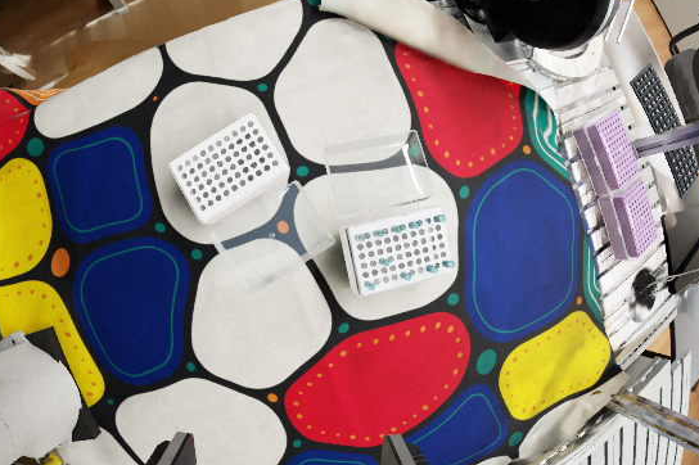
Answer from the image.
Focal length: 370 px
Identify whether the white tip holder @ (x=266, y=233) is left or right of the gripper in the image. Left
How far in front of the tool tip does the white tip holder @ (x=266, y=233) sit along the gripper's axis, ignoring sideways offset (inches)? About 11.7 in
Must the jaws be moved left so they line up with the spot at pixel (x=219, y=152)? Yes
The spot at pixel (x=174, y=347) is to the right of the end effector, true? No
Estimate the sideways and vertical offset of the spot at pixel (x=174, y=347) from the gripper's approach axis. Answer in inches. Left 6.2 in; down 2.4 in
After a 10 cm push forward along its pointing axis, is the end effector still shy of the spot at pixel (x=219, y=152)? Yes
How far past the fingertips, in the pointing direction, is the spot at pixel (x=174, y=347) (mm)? About 303 mm
